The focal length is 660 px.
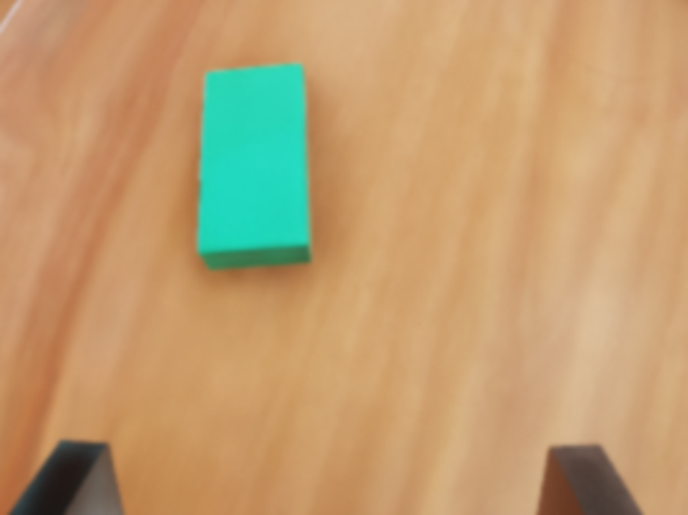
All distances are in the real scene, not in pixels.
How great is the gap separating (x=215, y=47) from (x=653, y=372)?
0.558ft

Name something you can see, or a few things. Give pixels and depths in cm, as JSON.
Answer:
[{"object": "green block", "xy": [261, 189], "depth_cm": 17.6}]

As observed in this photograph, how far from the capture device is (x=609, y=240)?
18.2 centimetres

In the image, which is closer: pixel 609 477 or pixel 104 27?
pixel 609 477

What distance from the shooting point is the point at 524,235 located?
0.18m

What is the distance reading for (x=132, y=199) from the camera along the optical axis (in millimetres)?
192

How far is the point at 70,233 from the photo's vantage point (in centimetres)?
18.9

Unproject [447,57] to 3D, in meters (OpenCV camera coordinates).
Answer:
(0.033, -0.065, 0.207)

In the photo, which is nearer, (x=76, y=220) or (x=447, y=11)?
(x=76, y=220)

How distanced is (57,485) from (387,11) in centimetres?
18.9

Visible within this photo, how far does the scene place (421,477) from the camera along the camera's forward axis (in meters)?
0.16

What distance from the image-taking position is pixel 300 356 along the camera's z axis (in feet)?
0.57

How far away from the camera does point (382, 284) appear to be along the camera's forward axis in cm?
17.9

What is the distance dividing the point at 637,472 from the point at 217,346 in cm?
11.9

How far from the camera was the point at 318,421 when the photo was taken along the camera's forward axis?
0.17 m

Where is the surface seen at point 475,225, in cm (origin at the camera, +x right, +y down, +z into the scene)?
(3.7, -0.9, 18.5)

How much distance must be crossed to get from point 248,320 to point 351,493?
0.176 ft

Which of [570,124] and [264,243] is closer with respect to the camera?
[264,243]
